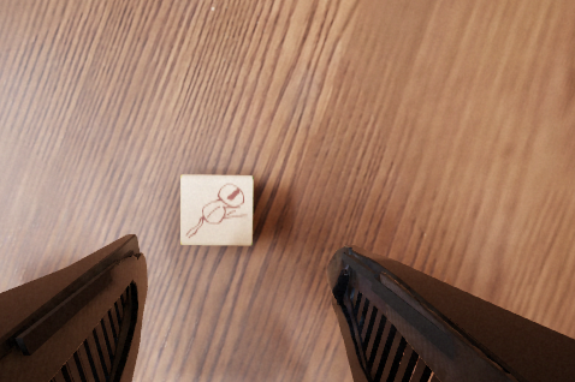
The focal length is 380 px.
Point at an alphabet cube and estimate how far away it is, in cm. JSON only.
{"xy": [206, 210], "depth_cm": 15.6}
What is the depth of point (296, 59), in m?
0.183
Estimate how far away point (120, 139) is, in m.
0.183
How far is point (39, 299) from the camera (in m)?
0.062
